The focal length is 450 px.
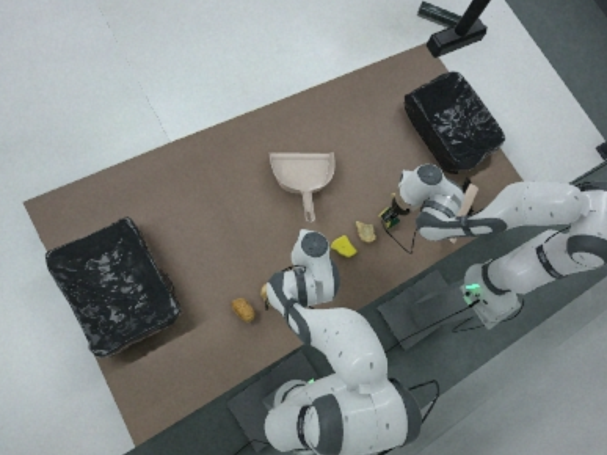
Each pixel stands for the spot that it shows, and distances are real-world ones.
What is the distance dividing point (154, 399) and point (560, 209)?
1181 mm

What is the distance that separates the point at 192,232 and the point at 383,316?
45.25 inches

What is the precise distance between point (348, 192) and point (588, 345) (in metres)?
1.133

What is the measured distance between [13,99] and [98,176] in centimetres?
37.7

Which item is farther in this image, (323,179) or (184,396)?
(323,179)

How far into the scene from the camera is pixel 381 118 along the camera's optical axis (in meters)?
1.686

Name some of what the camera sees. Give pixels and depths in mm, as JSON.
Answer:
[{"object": "black bag lined bin", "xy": [93, 272], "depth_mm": 1296}, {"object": "rail", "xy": [433, 11], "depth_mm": 1828}, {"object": "beige dustpan", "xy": [312, 168], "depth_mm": 1577}]

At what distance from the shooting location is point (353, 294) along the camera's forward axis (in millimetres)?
1464

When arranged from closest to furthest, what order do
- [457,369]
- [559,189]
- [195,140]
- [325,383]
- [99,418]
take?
[559,189] < [325,383] < [99,418] < [195,140] < [457,369]

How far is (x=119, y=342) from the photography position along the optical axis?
1.221 meters

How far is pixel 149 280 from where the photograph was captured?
130.1cm

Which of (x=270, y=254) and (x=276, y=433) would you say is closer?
(x=276, y=433)

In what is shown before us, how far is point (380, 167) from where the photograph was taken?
5.321ft

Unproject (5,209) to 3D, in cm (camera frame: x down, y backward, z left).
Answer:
(-5.4, -139.6, 88.4)

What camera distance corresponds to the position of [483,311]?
63.59 inches

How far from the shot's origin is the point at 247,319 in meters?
1.351

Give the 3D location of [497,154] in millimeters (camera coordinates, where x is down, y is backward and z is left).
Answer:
(-289, -1717, -771)

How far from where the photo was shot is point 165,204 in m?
1.464
